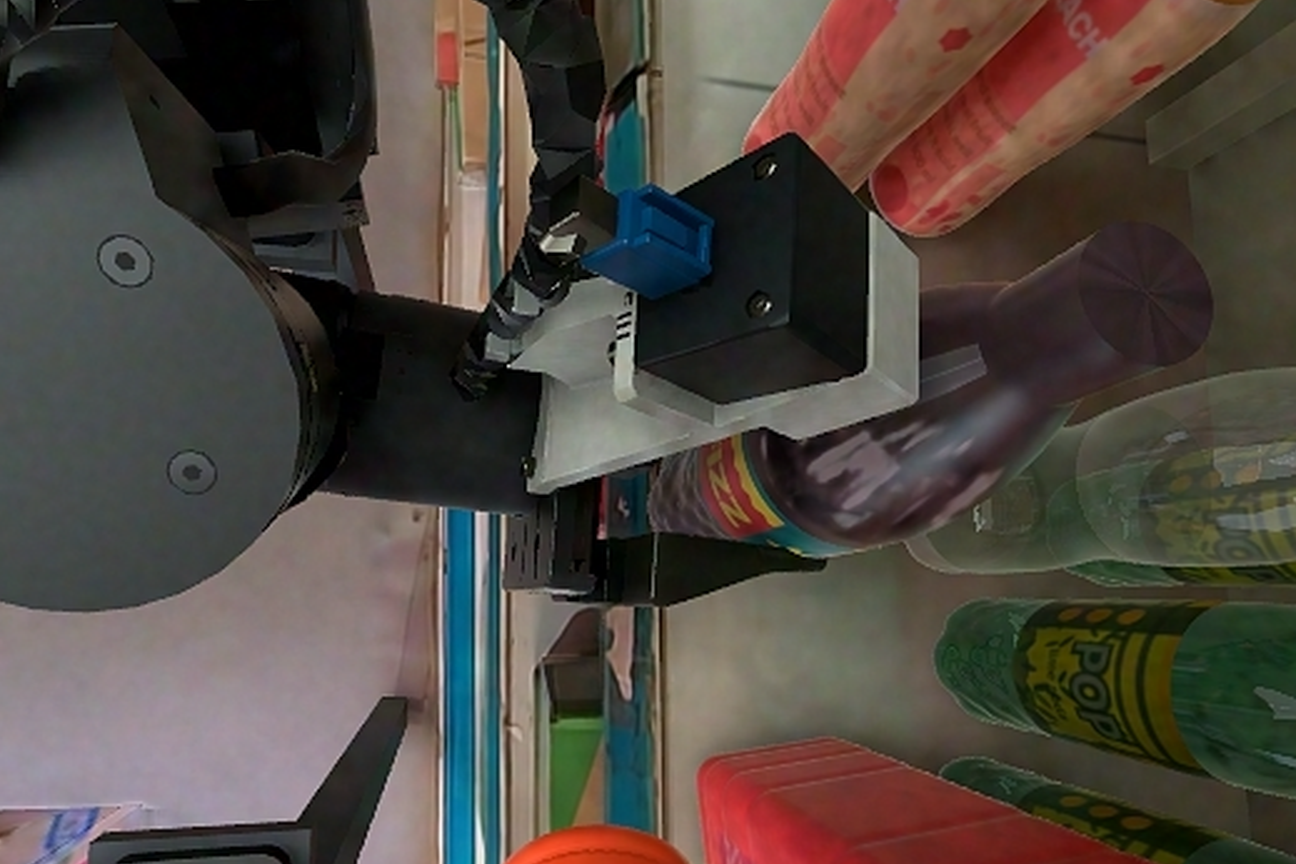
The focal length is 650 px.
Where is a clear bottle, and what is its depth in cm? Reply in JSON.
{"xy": [1247, 475], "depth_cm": 19.4}
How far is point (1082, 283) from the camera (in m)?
0.10
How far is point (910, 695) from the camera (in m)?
0.35
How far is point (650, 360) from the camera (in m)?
0.11
